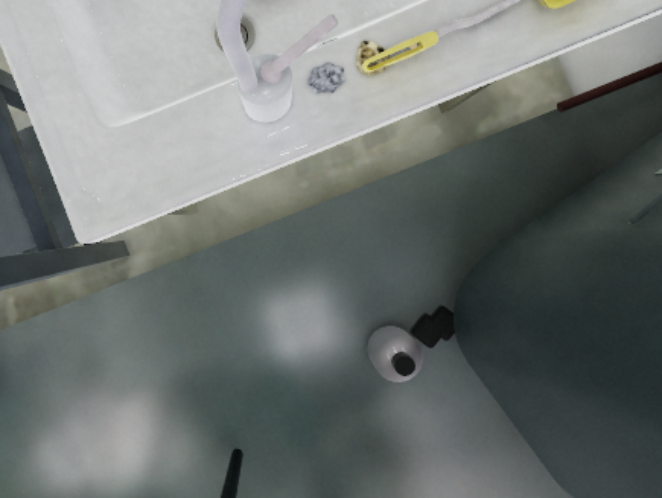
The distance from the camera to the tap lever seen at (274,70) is 553 millimetres.
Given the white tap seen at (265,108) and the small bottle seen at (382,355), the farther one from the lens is the small bottle.
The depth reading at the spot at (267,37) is 836 millimetres.
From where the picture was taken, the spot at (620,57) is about 1286 millimetres away.
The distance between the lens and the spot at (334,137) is 662 millimetres.
